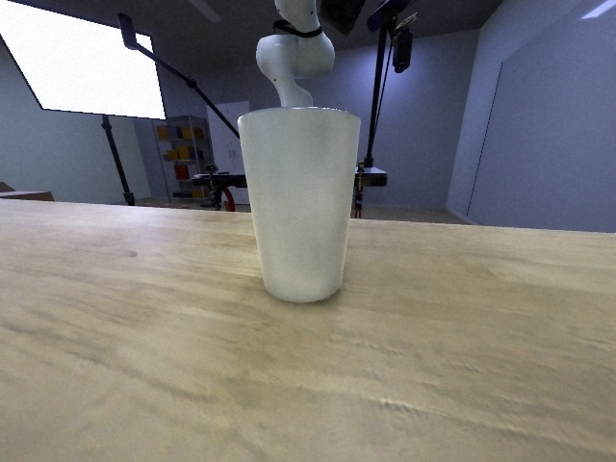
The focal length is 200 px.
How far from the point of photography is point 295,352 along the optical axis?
0.370 feet

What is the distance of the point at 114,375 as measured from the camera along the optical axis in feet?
0.334

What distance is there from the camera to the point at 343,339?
12.1 cm

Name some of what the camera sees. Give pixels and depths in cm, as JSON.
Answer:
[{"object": "white mug", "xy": [312, 229], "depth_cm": 12.9}]

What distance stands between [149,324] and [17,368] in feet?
0.183

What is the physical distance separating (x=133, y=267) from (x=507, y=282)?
0.357 m

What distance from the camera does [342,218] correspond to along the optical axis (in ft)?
0.456

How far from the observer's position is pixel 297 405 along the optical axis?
0.289 feet

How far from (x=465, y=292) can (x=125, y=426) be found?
218mm

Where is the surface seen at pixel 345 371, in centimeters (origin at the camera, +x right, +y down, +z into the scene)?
(1.9, 7.0, 10.2)

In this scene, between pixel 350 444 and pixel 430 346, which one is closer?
pixel 350 444

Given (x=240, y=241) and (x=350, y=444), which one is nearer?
(x=350, y=444)

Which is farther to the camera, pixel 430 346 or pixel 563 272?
pixel 563 272

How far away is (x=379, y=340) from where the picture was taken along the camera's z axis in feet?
0.393

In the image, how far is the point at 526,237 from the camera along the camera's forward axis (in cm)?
27.9

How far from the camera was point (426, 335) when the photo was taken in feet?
0.403

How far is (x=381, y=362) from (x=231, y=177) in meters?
0.702

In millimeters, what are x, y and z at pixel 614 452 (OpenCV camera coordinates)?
(109, 79, 72)
